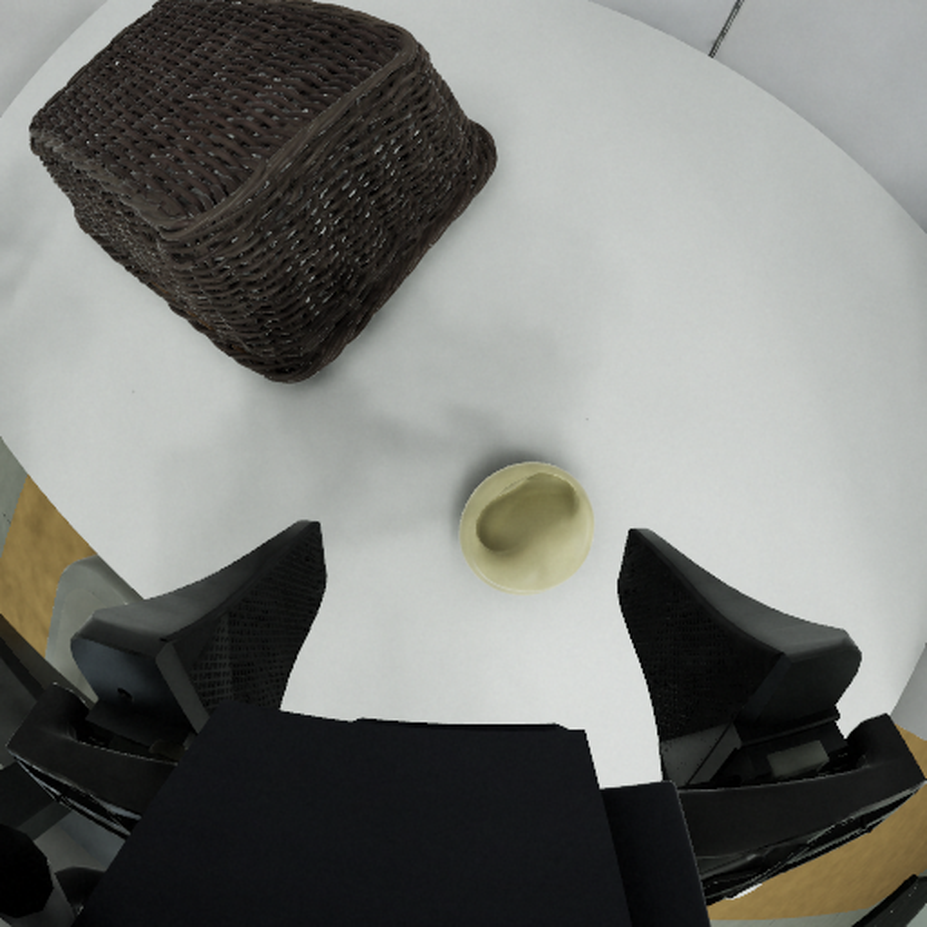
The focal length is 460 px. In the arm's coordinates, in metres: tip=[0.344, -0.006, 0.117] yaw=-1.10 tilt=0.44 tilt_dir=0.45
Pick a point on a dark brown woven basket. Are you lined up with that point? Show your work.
Dark brown woven basket: pixel (230, 35)
Where the gripper would land: (472, 527)
Gap right in the image ≈ -0.132 m
Gap up in the image ≈ 0.244 m
Image right, in the arm's axes = (cos(yaw), sin(yaw)) = (cos(-1.10), sin(-1.10)) = (0.454, -0.891)
Image up, in the arm's axes = (-sin(yaw), cos(yaw)) = (0.891, 0.454)
Move = gap right · image right + gap up · image up = -0.132 · (0.454, -0.891) + 0.244 · (0.891, 0.454) = (0.157, 0.228) m
Target = tip + move = (0.344, -0.006) + (0.157, 0.228) = (0.501, 0.222) m
Distance to move = √(0.157² + 0.228²) = 0.277 m
Lined up (within 0.02 m)? 0.277 ≥ 0.02, so no
